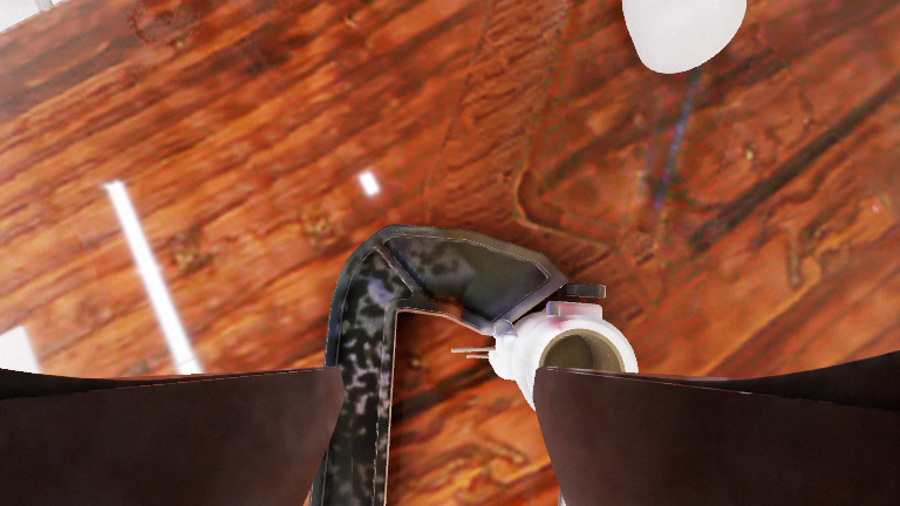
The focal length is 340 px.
Must the jaws be moved left so they line up with the surface at column 362, row 498?
yep
The gripper needs to line up with the surface at column 129, row 342; what side-to-side move does that take, in cm?
The left-right offset of the surface at column 129, row 342 with respect to the end effector is 17.4 cm left.
What do the fingertips have to move, sideways, up/down and forward/back, to reach the surface at column 660, row 121, in cm?
To land the fingertips on the surface at column 660, row 121, translate the gripper 12.8 cm right, 6.1 cm up and 14.0 cm forward.
wrist camera vertical offset from the tool axis to the surface at column 362, row 498
In cm, please.
The gripper's vertical error to the surface at column 362, row 498, expressed in its own frame, is 9.5 cm down.
If the end effector travels 5 cm straight along where it's pointed, does it stop short of the surface at column 362, row 498?
nope
